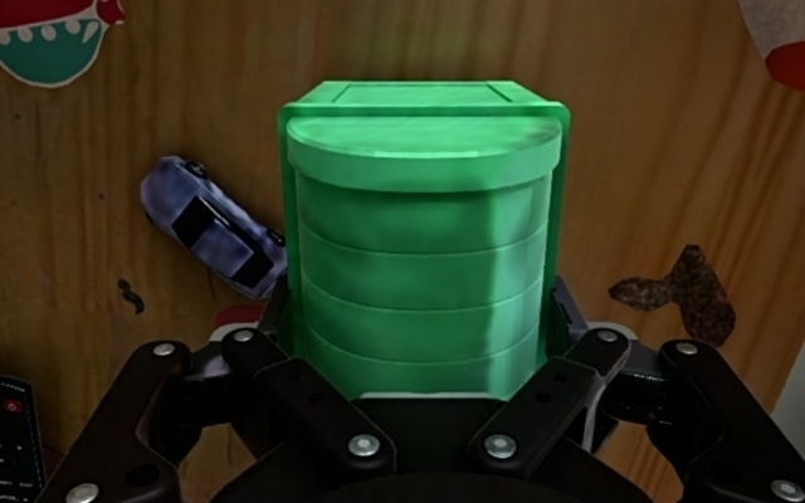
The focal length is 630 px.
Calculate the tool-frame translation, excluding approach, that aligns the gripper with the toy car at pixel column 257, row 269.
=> Left 73 millimetres / down 26 millimetres
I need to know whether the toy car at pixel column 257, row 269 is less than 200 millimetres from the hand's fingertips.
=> Yes
